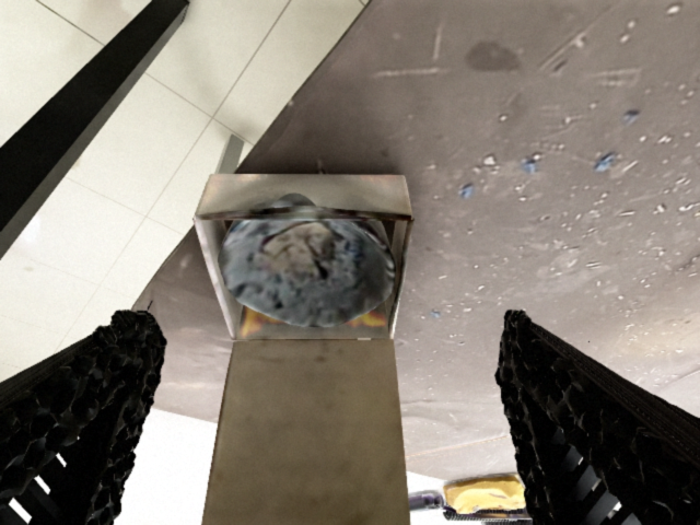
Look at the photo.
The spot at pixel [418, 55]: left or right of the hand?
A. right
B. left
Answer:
A.
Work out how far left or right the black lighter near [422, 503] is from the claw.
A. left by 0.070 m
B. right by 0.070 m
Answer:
B.
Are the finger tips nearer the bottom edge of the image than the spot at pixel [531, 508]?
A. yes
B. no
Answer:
B.
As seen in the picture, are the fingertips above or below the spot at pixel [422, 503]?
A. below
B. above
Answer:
B.
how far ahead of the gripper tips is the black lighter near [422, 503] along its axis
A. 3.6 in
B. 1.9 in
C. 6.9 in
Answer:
A.
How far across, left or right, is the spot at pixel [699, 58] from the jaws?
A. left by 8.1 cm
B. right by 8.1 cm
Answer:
B.
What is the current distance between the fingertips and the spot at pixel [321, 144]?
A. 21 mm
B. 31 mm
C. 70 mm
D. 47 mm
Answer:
D.
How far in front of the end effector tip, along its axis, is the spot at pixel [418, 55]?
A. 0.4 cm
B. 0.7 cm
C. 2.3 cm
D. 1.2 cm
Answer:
C.
